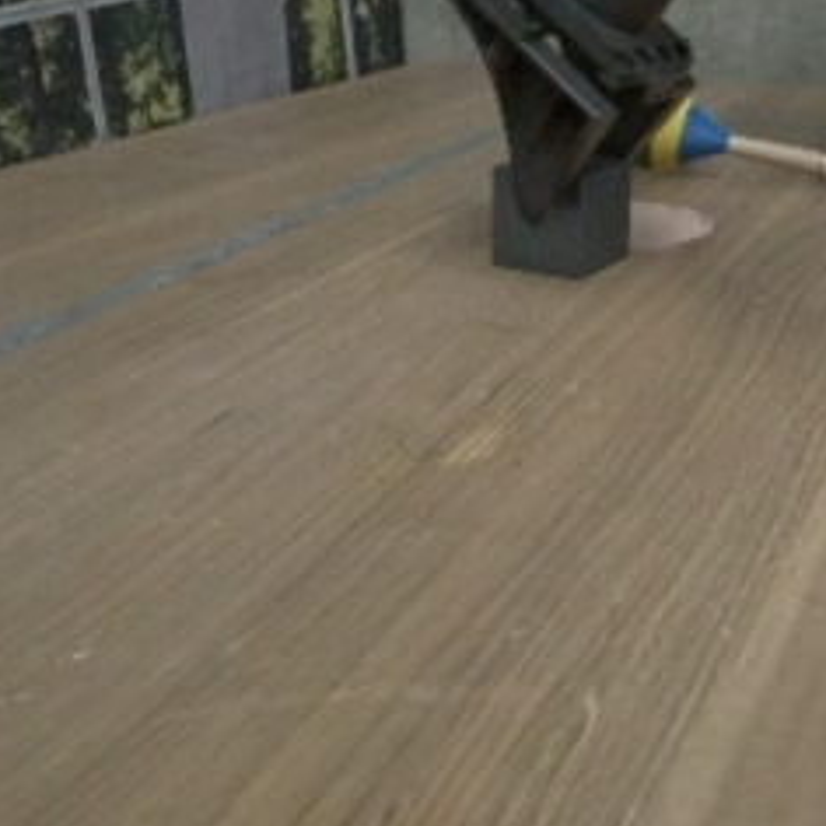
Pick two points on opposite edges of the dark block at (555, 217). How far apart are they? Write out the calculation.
Real size ≈ 7.1 cm
Edge pixels: (493, 217), (630, 217)
Size in pixels = 630 - 493 = 137 px
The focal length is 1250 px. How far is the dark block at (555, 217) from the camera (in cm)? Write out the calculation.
Distance from the camera = focal length · real size / size in pixels = 1250 · 7.1 / 137 = 64.8 cm
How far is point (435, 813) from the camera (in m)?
0.27
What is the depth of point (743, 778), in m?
0.28
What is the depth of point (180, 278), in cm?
61.9
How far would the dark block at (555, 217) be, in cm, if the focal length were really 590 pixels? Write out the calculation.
Distance from the camera = focal length · real size / size in pixels = 590 · 7.1 / 137 = 30.6 cm
